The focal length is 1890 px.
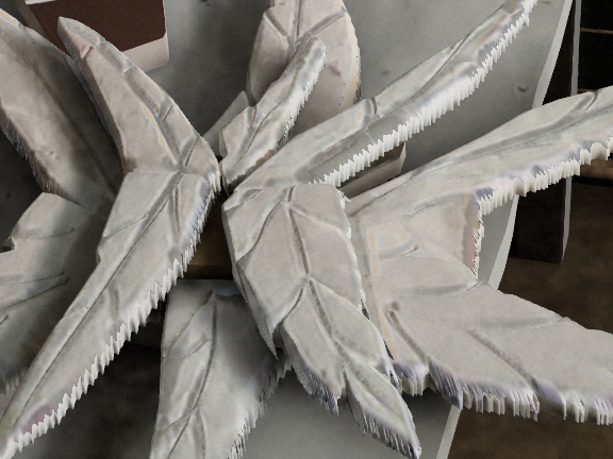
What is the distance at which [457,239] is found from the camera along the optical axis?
717mm

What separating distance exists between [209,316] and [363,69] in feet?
0.67

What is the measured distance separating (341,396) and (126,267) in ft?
0.34

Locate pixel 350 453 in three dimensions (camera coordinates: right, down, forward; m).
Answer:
(0.016, 0.081, 0.681)

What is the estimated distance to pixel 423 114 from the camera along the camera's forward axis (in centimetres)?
76.2

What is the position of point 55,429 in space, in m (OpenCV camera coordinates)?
(-0.092, 0.074, 0.697)

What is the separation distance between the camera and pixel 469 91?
780mm

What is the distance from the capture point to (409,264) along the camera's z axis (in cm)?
70.7

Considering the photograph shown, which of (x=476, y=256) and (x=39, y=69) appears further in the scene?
(x=39, y=69)

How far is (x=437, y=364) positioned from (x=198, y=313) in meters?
0.09

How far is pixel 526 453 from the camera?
4.606ft

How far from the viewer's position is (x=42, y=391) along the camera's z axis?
65.0cm

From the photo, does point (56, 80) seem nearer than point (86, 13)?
Yes

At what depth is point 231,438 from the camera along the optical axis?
2.126ft

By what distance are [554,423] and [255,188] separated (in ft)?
2.45

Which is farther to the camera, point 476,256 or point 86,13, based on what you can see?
point 86,13

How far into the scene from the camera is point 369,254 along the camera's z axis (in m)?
0.71
